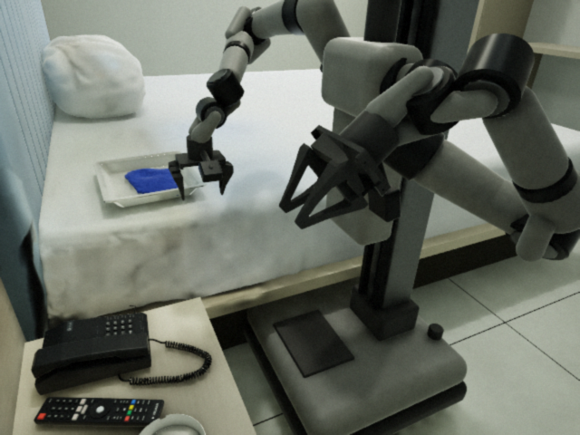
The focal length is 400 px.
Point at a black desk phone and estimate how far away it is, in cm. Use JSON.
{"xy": [72, 370], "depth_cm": 72.6}
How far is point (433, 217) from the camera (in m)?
1.314
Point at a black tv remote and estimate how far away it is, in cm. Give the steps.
Position in the image: (85, 417)
Edges: (39, 411), (162, 413)
Apparent size = √((162 - 39)² + (413 - 411)²) = 123 px
Actual size ≈ 21.1 cm
Depth = focal length · actual size / apparent size = 400 · 21.1 / 123 = 68.6 cm
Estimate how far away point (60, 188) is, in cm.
105.4
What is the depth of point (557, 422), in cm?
112.1
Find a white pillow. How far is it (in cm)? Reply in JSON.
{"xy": [120, 89], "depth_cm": 154.2}
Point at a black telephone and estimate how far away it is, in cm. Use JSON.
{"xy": [140, 343], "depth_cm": 77.8}
